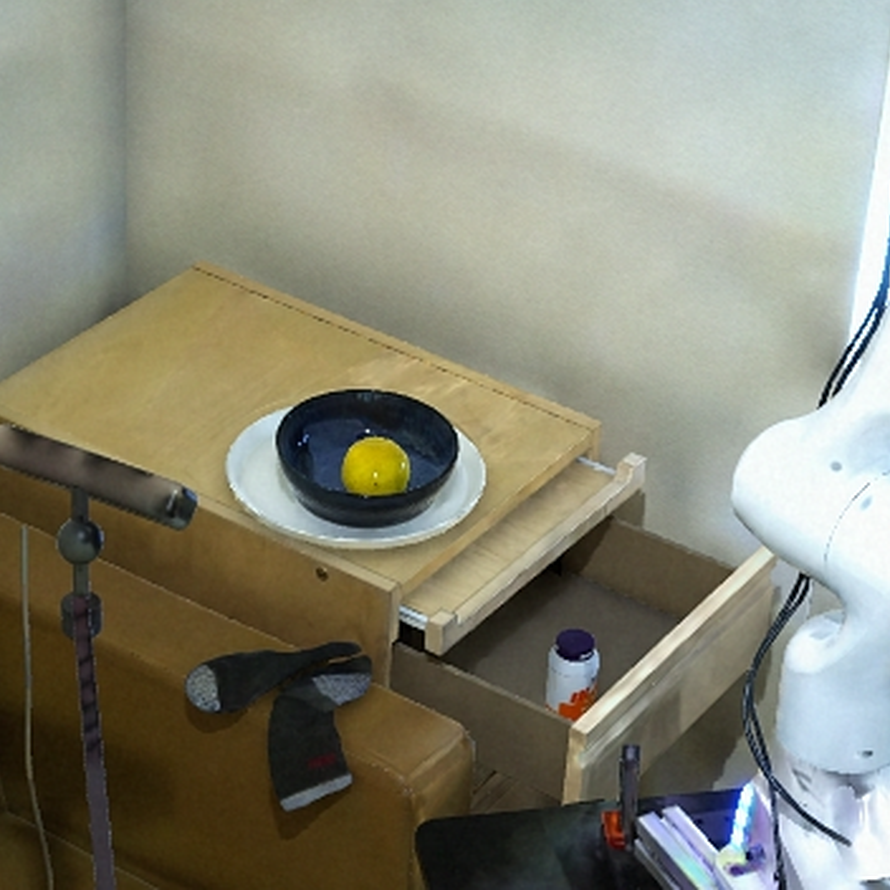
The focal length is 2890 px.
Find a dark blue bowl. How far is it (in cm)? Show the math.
Location: (413, 426)
Edges: (278, 458), (457, 458)
Size in the image = 457 - 278 = 179 px
Physical size: about 17.9 cm
Distance = focal length * physical size / size in the image = 2890 * 17.9 / 179 = 289.0 cm
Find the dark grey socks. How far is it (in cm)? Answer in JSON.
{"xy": [246, 676], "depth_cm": 270.7}
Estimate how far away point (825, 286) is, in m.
2.997
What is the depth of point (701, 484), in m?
3.198
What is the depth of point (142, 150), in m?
3.437
